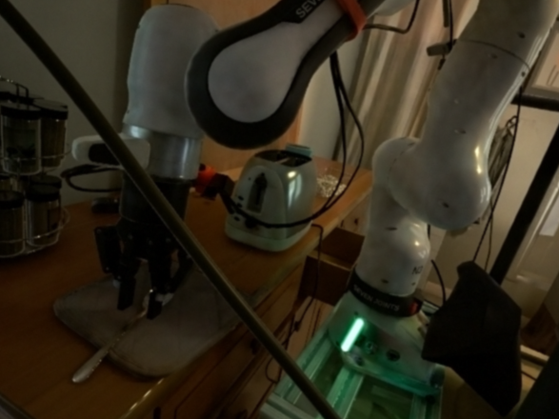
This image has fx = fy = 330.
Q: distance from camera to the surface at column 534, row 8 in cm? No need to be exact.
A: 41 centimeters.
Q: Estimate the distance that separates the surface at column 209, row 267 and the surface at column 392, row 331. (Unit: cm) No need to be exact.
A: 54 centimeters.
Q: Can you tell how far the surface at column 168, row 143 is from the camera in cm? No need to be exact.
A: 36 centimeters.
